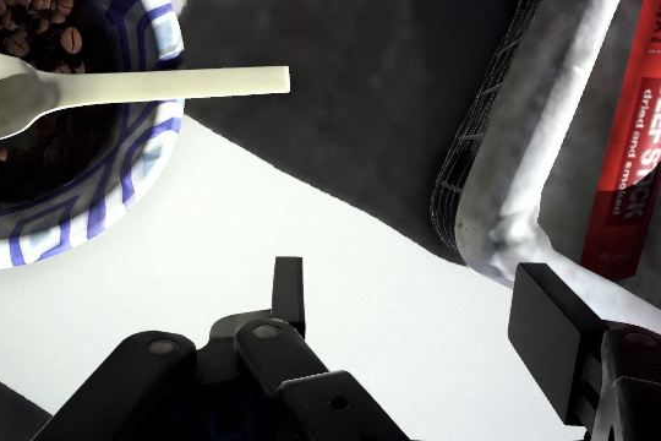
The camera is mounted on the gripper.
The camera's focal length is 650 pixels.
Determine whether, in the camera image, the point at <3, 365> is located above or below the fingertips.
below

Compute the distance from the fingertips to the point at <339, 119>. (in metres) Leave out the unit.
0.158

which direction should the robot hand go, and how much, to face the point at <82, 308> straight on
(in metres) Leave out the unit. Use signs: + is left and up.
[+0.119, -0.057]

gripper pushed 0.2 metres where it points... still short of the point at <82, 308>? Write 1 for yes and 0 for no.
0

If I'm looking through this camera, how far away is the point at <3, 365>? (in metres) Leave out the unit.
0.280

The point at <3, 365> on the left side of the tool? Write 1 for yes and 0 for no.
1

